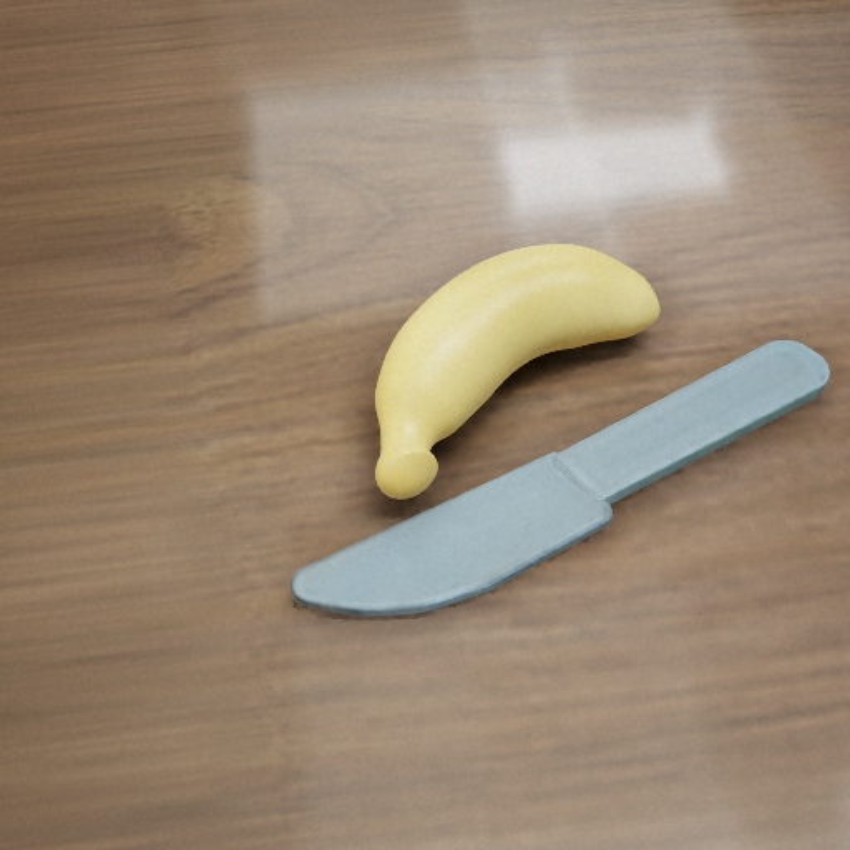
What's the z-distance of the light blue knife from the camera?
Answer: 171 mm
Give me the longest visible dimension of the light blue knife.
Answer: 99 mm
